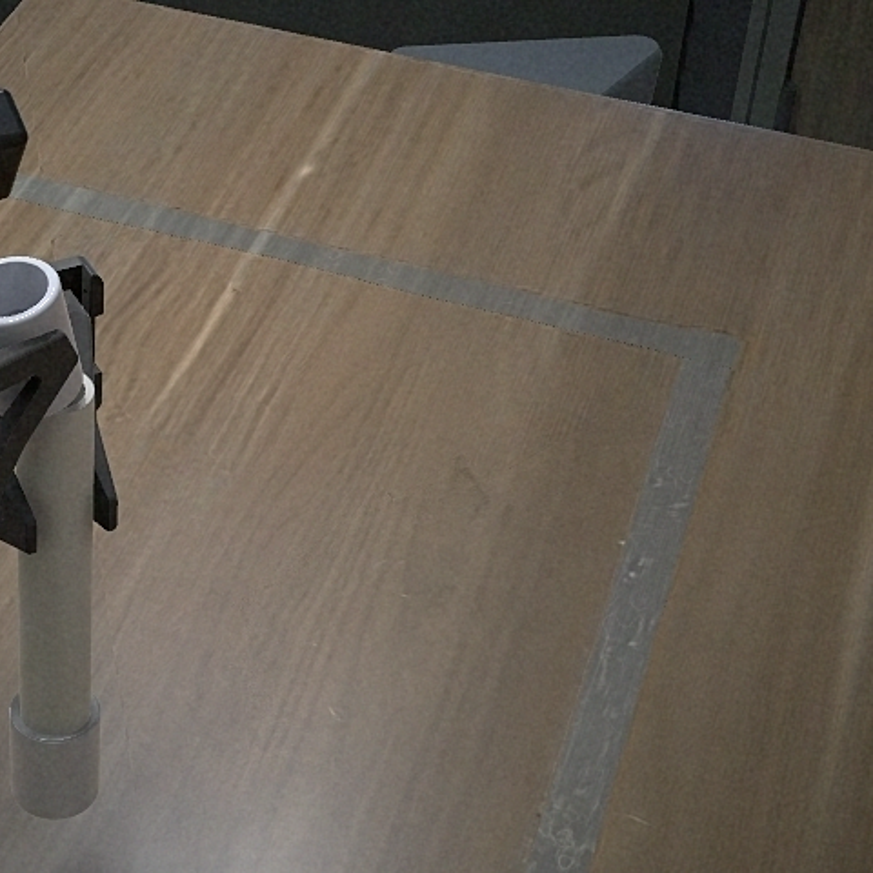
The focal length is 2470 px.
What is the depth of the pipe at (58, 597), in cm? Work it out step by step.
True size: about 2.6 cm
Edges: (18, 597), (92, 597)
Size in the image = 92 - 18 = 74 px
Depth = focal length * true size / size in the image = 2470 * 2.6 / 74 = 86.8 cm
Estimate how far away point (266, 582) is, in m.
1.10
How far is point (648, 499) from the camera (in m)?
1.15
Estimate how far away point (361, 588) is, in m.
1.10
